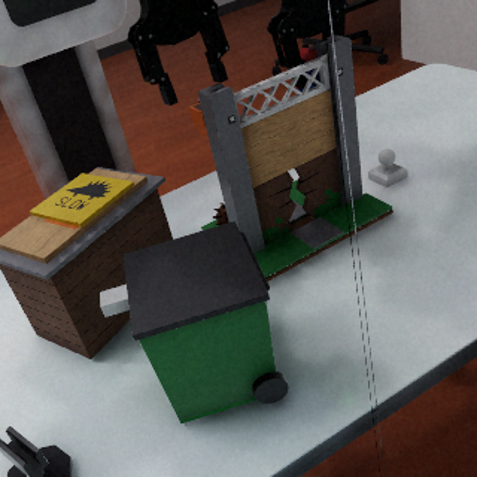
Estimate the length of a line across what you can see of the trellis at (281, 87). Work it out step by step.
Actual size ≈ 3.9 cm
Edge pixels: (276, 74), (289, 107)
Apparent size = sqrt((289 - 276)^2 + (107 - 74)^2) = 35 px
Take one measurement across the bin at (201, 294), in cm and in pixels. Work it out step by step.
Actual size ≈ 15.4 cm
Edge pixels: (168, 241), (219, 411)
Apparent size = sqrt((219 - 168)^2 + (411 - 241)^2) = 177 px
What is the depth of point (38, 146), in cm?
96.3
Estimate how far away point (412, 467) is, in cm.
118.0
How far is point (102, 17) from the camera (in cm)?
75.0
